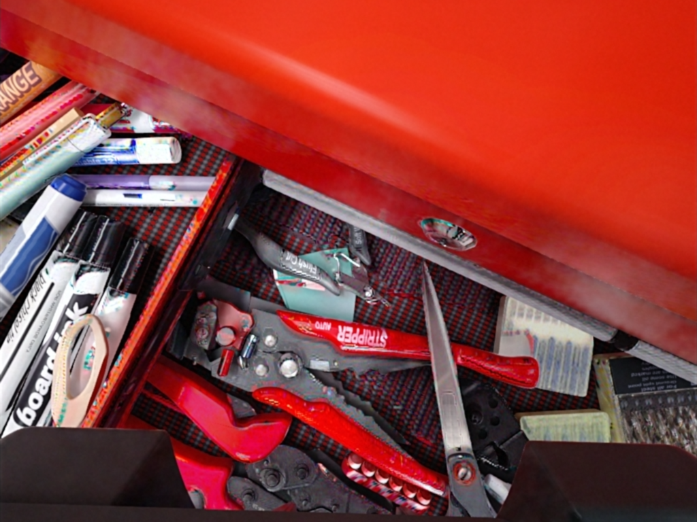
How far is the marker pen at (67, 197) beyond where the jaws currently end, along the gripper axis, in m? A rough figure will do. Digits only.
0.08

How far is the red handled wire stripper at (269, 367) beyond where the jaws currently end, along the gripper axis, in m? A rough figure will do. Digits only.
0.09

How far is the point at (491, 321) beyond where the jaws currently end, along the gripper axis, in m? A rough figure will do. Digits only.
0.12

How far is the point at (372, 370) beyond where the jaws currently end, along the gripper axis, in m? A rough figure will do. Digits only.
0.10

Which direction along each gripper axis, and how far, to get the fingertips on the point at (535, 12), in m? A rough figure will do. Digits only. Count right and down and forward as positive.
(0.05, -0.16, 0.01)

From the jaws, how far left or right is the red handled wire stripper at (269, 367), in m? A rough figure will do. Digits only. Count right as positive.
-0.05

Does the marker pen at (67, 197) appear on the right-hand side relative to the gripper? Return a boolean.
False

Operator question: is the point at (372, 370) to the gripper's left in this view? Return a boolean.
False

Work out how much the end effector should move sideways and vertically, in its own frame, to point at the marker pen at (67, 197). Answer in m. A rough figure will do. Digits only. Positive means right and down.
(-0.13, -0.10)

